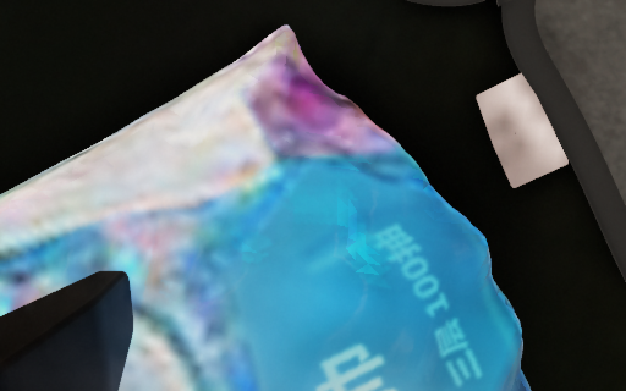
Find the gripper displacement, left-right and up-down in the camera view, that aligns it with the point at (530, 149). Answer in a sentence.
Shift 41 millimeters to the right and 1 millimeter up.
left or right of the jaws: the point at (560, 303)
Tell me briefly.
Right.
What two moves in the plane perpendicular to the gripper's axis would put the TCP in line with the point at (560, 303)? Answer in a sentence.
The alignment correction needed for the point at (560, 303) in the gripper's own frame is 53 millimeters to the right and 41 millimeters down.
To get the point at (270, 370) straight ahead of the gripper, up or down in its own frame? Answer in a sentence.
In the gripper's frame, the vertical direction toward the point at (270, 370) is down.
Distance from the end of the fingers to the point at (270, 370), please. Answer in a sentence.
The gap is 46 millimeters.
